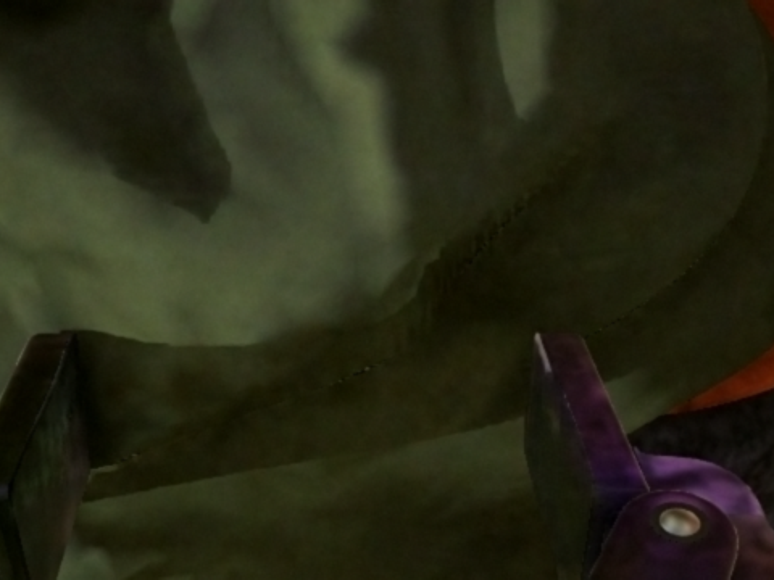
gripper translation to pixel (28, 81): 1.6 in left; 1.6 in up; 0.4 in forward
